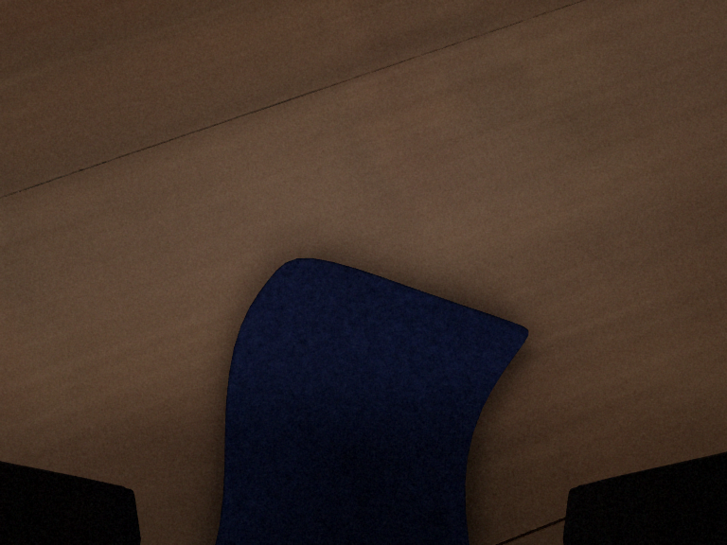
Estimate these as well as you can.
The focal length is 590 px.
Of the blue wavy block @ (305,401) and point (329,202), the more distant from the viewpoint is point (329,202).
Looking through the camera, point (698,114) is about 7.5 inches away.
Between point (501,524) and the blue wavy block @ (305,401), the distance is 2.6 inches.
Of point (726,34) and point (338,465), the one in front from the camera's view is point (338,465).
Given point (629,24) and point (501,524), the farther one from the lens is point (629,24).
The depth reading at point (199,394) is 6.9 inches.
